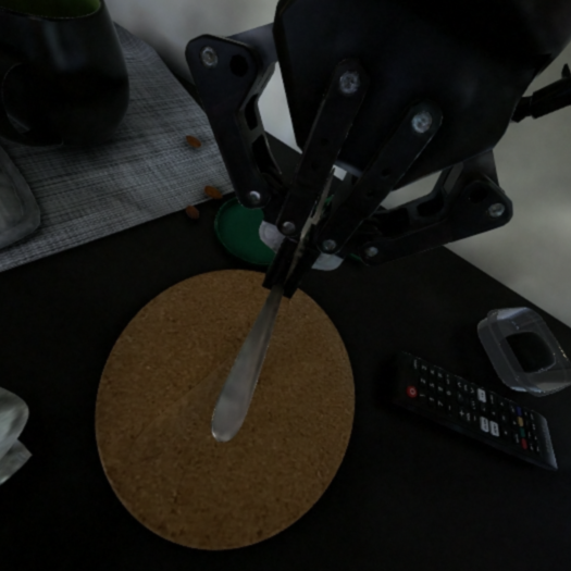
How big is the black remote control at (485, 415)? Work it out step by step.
Actual size ≈ 16.8 cm
Endpoints: (388, 372), (551, 444)
Apparent size = √((551 − 388)² + (444 − 372)²) = 178 px
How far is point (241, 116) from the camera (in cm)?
10.2
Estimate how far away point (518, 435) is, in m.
0.250
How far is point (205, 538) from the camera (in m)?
0.159
